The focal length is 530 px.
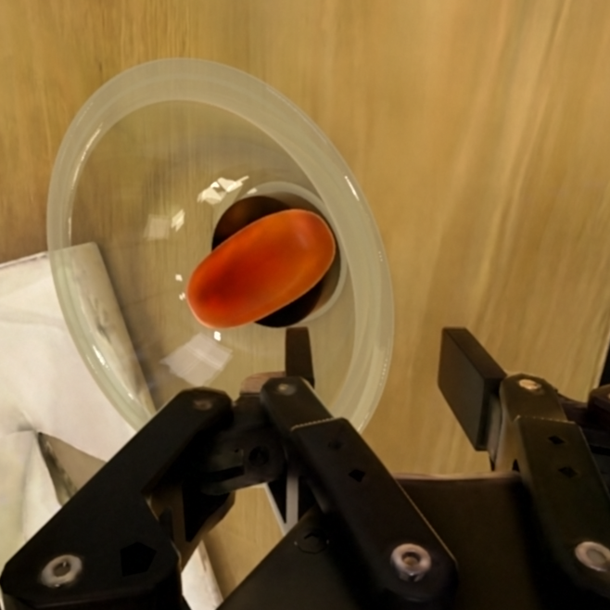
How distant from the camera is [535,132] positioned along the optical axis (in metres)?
0.203

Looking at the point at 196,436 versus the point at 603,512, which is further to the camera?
the point at 196,436

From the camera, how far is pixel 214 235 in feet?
0.875

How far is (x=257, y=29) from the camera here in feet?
0.817

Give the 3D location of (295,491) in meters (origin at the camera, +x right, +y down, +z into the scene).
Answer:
(-0.002, 0.036, 0.103)

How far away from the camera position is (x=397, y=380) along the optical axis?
26.8 cm

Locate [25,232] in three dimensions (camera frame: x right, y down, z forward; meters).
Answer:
(-0.207, -0.055, 0.393)

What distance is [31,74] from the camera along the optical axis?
33.9 centimetres

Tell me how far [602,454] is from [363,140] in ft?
0.541

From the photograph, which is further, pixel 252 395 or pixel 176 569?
pixel 252 395

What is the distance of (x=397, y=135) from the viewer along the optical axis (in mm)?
231

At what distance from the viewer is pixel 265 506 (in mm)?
346

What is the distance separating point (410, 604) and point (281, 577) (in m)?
0.019

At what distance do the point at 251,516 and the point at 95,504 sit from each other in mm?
291

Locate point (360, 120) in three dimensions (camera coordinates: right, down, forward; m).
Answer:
(0.025, -0.083, 0.237)

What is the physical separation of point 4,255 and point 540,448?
0.430 meters

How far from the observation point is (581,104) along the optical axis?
19.3cm

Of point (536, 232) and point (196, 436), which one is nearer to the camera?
point (196, 436)

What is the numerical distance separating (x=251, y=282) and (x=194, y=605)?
26.8 centimetres

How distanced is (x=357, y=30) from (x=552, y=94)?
0.085m

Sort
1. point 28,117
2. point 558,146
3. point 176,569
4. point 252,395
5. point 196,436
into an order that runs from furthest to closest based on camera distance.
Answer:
point 28,117, point 558,146, point 252,395, point 196,436, point 176,569

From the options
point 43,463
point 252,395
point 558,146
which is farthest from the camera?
point 43,463

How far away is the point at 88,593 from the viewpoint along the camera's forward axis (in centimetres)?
7.1
